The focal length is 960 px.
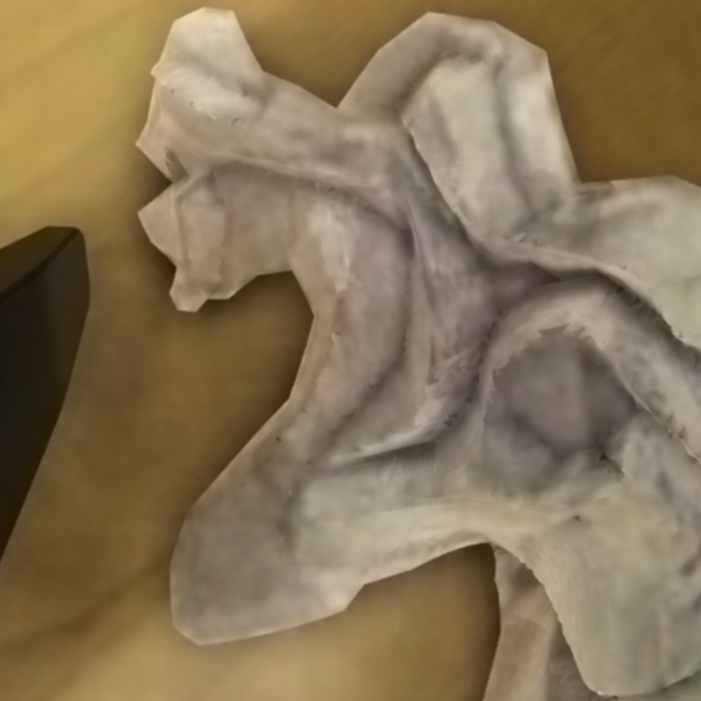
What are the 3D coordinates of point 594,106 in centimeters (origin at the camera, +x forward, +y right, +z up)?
(14.4, 3.7, 3.7)

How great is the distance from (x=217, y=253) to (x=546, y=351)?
47mm

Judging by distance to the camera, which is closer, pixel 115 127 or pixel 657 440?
pixel 657 440

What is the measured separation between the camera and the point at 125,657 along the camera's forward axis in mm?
141

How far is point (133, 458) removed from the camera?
142 mm

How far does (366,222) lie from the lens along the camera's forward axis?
112 mm

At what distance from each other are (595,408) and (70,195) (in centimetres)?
8.6

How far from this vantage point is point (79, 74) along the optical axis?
5.72 inches

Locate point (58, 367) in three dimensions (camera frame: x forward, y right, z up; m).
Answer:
(0.103, -0.032, -0.002)

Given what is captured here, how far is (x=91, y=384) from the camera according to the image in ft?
0.468

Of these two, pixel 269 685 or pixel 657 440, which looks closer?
pixel 657 440

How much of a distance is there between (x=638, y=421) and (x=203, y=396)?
67 millimetres

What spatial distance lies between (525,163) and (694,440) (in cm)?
3.3

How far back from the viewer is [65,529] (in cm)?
14.2

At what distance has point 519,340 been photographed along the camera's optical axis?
104 mm

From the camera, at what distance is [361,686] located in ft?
0.459
